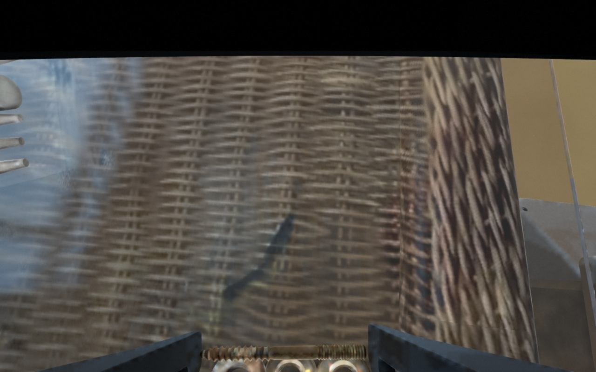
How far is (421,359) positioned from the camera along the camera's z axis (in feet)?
0.23

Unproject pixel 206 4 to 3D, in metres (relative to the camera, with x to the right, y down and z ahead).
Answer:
(-0.009, -0.018, 0.029)

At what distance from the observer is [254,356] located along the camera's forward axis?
0.11 metres

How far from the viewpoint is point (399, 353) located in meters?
0.08

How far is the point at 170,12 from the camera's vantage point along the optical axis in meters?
0.03

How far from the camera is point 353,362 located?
12.9 centimetres

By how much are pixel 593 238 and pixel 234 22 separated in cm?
75.9

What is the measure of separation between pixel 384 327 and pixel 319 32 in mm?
105

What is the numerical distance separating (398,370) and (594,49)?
0.09m

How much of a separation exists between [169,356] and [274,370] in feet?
0.18

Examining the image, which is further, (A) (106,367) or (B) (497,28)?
(A) (106,367)

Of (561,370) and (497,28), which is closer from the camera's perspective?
(497,28)

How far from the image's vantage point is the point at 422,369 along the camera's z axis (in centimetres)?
7.0

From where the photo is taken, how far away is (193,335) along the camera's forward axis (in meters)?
0.11

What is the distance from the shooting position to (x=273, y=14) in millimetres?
29

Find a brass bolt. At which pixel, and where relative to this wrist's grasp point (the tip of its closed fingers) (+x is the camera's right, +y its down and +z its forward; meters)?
[229,355], offset (-0.022, 0.002, -0.004)

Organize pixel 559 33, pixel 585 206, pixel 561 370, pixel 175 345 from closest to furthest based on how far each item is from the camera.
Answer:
pixel 559 33
pixel 561 370
pixel 175 345
pixel 585 206

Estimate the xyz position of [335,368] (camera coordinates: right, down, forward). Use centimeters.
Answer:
(1.6, 7.9, 12.4)
